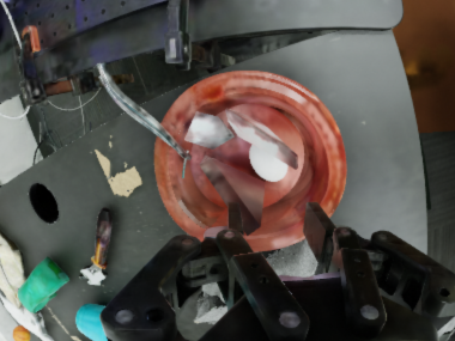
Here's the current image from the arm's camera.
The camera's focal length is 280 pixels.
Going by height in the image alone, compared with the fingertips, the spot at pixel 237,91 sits higher.
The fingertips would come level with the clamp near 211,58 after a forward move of 16 cm.
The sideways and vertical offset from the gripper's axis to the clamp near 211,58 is 4 cm to the left and 11 cm up.
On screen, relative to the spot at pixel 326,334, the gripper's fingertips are higher.
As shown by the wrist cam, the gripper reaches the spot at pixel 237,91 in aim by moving up.
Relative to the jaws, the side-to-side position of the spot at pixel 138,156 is 13 cm to the left.
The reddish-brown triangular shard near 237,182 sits 7 cm from the gripper's fingertips.
